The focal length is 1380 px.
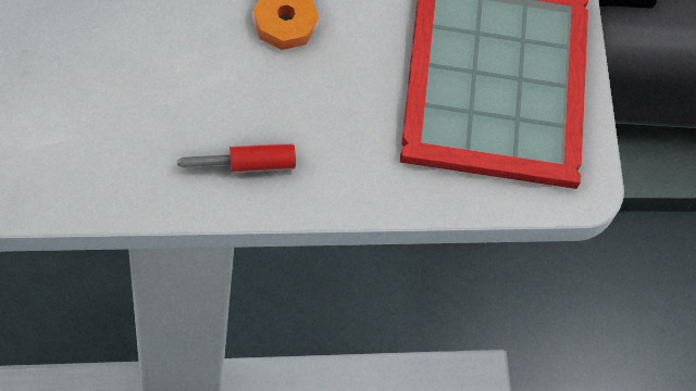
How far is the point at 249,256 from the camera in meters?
1.611

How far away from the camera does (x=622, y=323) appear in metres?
1.626

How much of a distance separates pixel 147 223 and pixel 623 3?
0.809 m

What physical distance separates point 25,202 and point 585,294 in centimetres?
91.2

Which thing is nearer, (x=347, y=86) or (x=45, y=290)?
(x=347, y=86)

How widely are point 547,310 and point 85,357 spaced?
536 mm

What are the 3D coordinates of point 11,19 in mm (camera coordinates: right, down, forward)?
(-227, -119, 929)

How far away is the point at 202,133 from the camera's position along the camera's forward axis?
0.908m

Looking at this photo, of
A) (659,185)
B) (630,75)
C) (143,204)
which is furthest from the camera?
(659,185)

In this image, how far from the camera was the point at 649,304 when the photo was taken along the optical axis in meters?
1.640

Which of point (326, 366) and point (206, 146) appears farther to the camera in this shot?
point (326, 366)

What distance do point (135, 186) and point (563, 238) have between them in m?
0.286

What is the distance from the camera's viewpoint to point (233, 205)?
888 millimetres

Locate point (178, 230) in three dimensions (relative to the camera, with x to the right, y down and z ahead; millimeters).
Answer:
(-107, 22, 877)

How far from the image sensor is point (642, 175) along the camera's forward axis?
1.669 metres

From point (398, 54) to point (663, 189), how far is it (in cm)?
79.9

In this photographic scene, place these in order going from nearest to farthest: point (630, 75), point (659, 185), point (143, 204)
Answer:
1. point (143, 204)
2. point (630, 75)
3. point (659, 185)

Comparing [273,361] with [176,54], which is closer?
[176,54]

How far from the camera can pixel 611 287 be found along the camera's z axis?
164.5 cm

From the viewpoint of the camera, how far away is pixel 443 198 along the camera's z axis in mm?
907

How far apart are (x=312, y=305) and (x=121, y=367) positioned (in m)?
0.230

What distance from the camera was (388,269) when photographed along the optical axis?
162.3cm

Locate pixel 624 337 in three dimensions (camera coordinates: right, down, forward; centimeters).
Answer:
(32.5, 16.6, 161.9)
